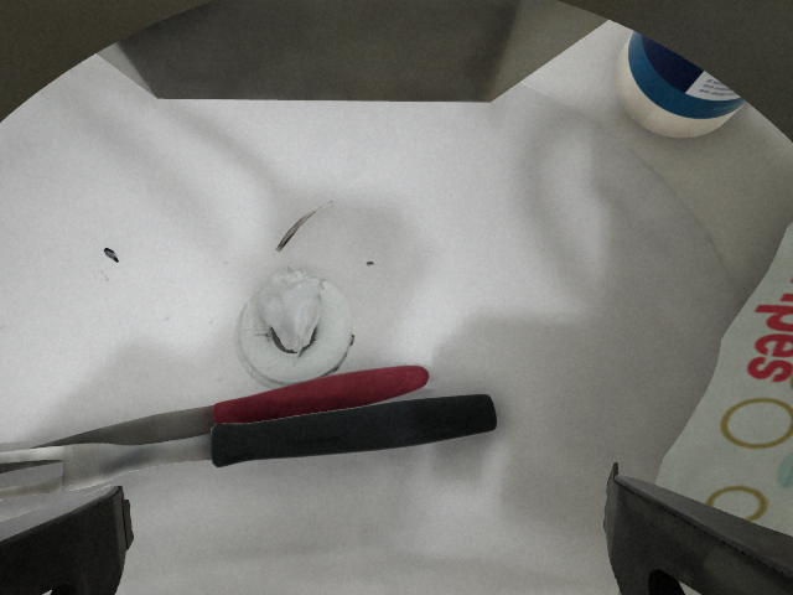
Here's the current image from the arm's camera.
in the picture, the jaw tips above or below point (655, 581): above
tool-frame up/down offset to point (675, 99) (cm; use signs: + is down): -8
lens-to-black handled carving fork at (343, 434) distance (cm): 24
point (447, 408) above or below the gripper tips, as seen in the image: above
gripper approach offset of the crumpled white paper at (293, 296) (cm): 19
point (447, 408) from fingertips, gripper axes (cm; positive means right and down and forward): [3, 4, 13]
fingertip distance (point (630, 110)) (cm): 18
